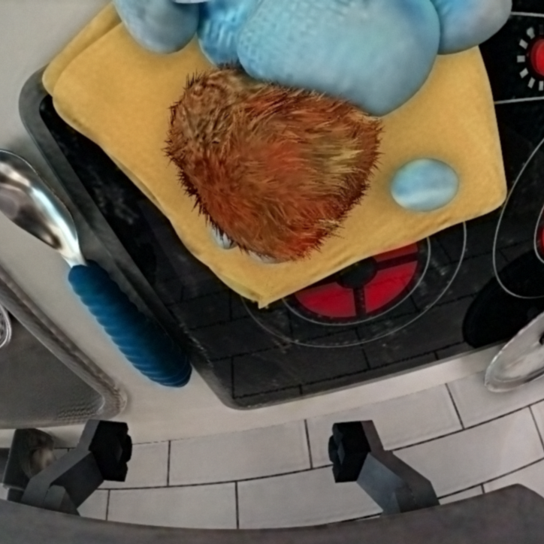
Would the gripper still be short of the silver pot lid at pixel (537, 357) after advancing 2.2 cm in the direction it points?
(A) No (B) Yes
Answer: (B)
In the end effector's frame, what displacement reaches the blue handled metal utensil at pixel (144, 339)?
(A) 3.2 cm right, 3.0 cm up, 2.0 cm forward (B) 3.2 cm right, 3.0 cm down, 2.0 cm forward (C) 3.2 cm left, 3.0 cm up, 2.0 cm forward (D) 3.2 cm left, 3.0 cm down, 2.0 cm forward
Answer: (C)
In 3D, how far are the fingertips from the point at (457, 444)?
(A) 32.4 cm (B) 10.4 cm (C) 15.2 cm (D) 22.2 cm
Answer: (C)
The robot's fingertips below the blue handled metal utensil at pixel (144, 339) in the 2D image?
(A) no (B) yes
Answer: (B)
